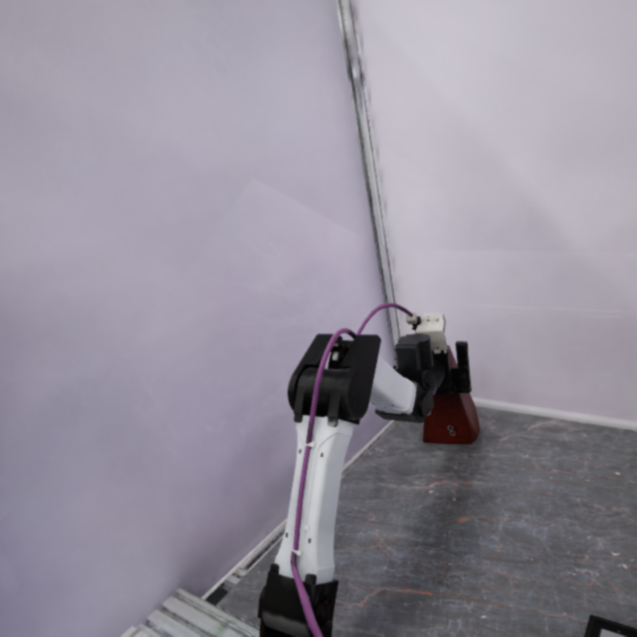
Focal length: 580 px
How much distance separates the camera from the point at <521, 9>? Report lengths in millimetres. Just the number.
1023
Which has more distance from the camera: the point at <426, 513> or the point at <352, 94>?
point at <352, 94>
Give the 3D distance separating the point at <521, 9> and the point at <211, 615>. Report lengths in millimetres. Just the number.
1139
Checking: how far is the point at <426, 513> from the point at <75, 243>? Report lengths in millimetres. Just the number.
720
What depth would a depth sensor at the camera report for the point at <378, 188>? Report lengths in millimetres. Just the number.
1306
